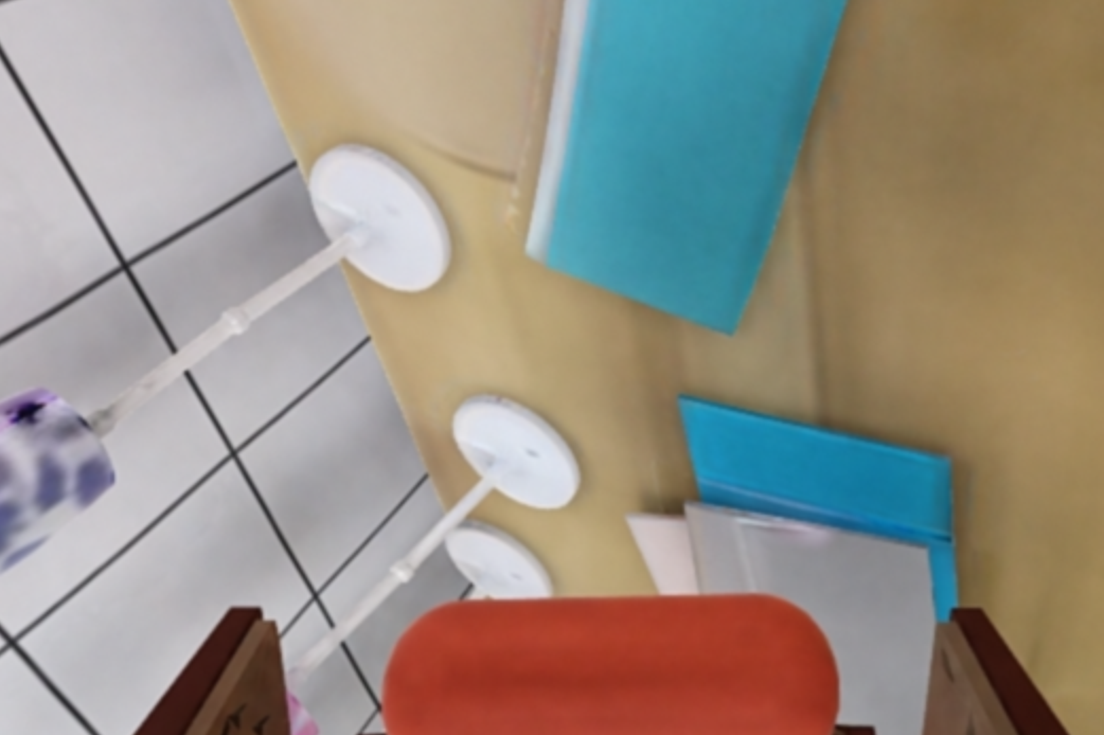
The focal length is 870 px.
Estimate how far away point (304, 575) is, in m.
0.426
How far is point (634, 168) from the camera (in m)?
0.258
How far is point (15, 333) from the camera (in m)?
0.299
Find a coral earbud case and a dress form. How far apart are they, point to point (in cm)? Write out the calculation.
Coral earbud case: pixel (554, 721), depth ~ 9.8 cm
Dress form: pixel (30, 464), depth ~ 21.5 cm
Offset across the image ~ 13.9 cm
Depth offset = 21.5 - 9.8 = 11.7 cm
Total distance = sqrt(offset across the image**2 + depth offset**2) = sqrt(13.9**2 + 11.7**2) = 18.2 cm
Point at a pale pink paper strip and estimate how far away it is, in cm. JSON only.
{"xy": [670, 530], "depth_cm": 34.2}
